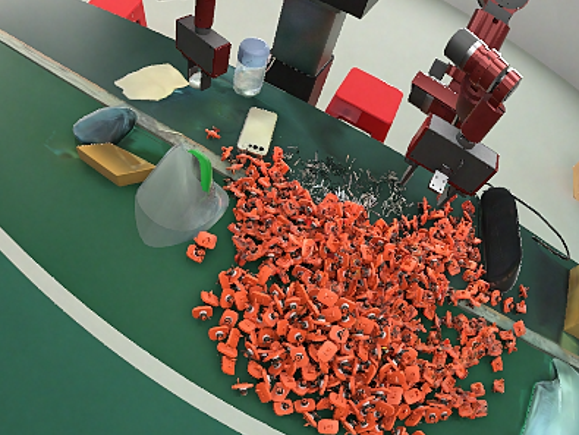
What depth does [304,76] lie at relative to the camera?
3.280ft

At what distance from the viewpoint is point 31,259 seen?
0.610m

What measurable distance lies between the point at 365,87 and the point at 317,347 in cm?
122.1

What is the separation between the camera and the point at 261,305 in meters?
0.702

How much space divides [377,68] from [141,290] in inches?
91.33

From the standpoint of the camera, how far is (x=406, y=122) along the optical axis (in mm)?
2209

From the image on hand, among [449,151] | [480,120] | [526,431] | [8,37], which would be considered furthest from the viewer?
[8,37]

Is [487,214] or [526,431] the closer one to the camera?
[526,431]

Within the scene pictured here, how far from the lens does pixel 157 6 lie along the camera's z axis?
228.9 centimetres

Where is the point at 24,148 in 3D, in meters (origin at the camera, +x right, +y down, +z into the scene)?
(-0.628, -0.147, 0.727)

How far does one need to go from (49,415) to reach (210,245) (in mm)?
441

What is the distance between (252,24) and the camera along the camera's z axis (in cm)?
239.2

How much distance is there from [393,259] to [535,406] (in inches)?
20.62

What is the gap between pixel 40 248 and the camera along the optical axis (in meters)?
0.636

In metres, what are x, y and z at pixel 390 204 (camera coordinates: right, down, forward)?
(0.242, -0.029, 0.881)

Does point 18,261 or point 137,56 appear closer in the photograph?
point 18,261

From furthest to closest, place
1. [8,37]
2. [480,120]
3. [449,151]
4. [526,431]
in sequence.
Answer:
1. [8,37]
2. [526,431]
3. [449,151]
4. [480,120]

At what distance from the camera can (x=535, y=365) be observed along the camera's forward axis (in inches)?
29.83

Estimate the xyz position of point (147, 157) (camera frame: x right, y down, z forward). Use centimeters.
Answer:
(-32.1, -13.2, 80.2)

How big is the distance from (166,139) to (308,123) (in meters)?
0.365

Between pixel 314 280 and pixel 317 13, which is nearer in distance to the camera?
pixel 314 280

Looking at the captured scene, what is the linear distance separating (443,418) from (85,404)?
650 mm

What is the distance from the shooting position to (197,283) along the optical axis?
0.692 m
